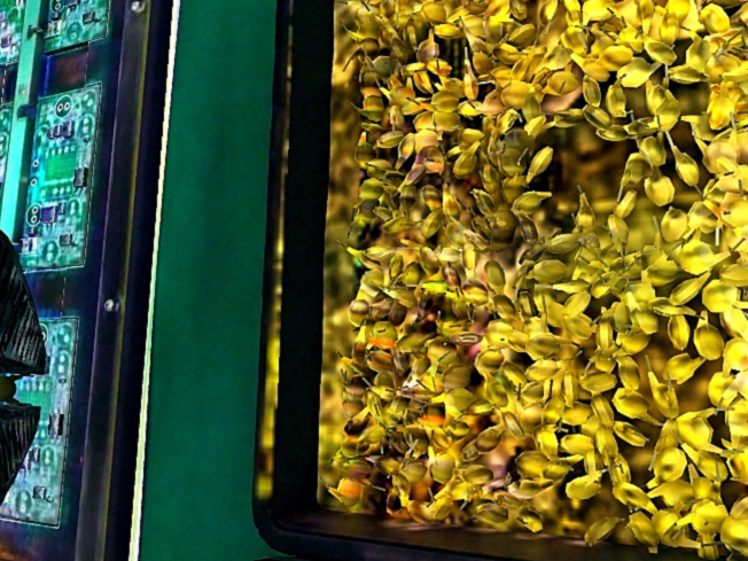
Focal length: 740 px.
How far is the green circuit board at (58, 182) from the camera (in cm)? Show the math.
Physical size ≈ 6.6 cm
Endpoints: (50, 267), (67, 91)
Apparent size = √((67 − 50)² + (267 − 91)²) = 177 px
Depth = focal length × physical size / apparent size = 740 × 6.6 / 177 = 27.6 cm
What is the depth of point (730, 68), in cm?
14.4
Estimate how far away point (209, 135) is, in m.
0.219
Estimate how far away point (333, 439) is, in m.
0.174
